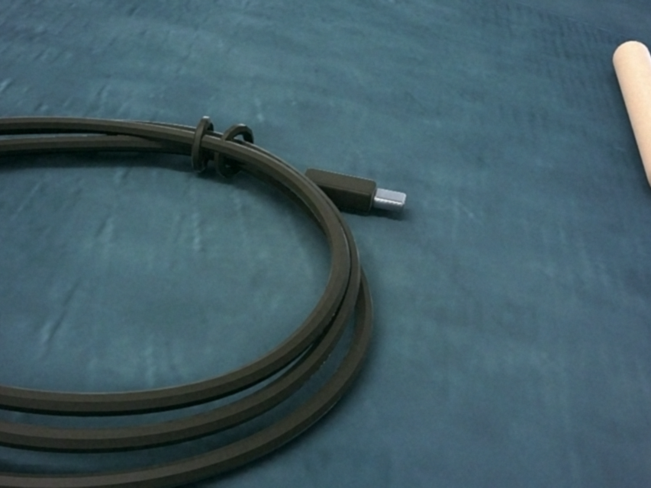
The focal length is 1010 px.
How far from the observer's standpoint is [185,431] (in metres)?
0.14

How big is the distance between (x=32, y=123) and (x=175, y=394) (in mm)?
97

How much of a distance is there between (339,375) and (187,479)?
3.3 cm

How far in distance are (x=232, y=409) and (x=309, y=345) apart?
0.064ft

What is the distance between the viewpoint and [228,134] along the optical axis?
0.22 metres

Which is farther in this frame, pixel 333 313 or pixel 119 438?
pixel 333 313

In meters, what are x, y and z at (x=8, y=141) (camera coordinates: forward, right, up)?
(0.215, -0.068, 0.022)

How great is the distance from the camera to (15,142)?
8.47 inches

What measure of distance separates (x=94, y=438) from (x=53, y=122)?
101 mm

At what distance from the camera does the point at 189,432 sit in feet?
0.47

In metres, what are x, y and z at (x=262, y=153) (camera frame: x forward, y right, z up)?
(0.215, -0.014, 0.019)

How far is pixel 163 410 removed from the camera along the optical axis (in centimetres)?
14.5

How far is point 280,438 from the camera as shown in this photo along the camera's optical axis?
15.1 cm

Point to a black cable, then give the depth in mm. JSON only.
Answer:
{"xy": [319, 325], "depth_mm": 164}

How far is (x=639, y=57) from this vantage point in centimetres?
29.8

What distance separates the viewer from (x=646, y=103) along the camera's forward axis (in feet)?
0.88

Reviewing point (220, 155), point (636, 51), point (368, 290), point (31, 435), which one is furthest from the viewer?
point (636, 51)

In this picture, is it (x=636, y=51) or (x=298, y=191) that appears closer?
(x=298, y=191)
